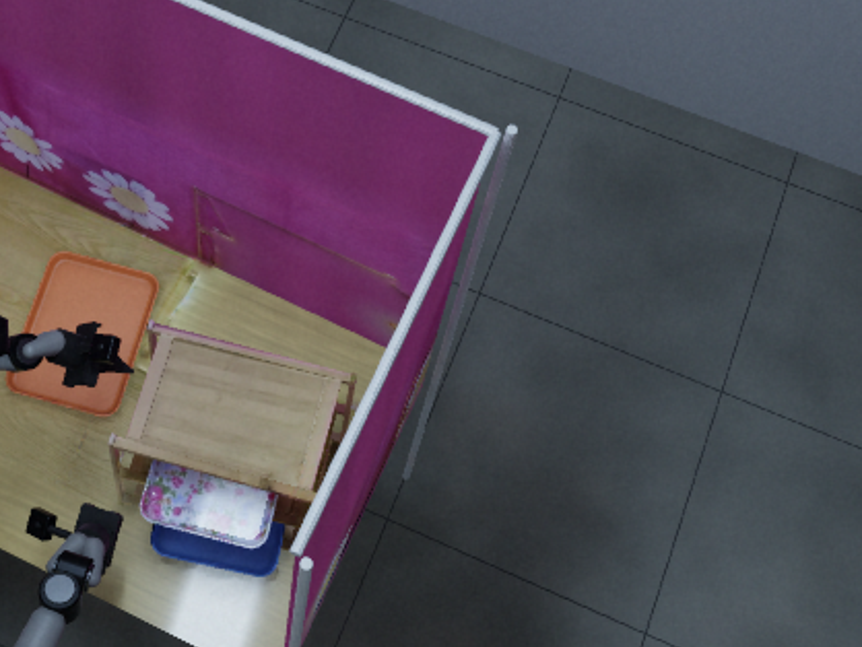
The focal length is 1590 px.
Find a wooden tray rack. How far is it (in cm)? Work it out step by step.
Pixel: (234, 409)
Endpoints: (134, 410), (325, 463)
Span in pixels = √((325 − 134)² + (463 − 410)²) = 198 px
Actual span ≈ 35.3 cm
Depth = focal length × actual span / span in pixels = 1590 × 35.3 / 198 = 283.5 cm
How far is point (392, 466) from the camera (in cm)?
363.7
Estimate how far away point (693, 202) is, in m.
3.970
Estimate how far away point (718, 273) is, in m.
3.874
